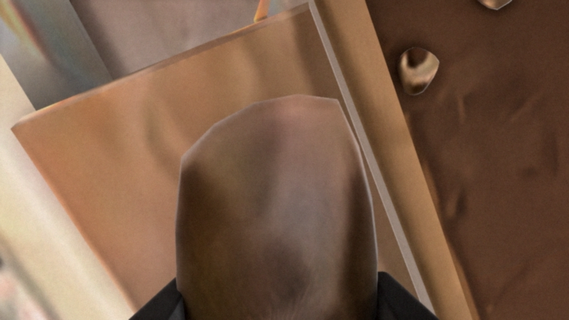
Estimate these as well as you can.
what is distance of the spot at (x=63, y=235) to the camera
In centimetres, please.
20.5
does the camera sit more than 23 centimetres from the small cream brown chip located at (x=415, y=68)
Yes
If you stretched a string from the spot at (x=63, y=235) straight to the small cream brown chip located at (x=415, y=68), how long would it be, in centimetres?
25.1
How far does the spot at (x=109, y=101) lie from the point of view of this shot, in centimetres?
15.5
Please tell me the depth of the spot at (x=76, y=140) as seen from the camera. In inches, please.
6.3
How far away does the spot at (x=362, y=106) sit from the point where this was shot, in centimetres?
32.6
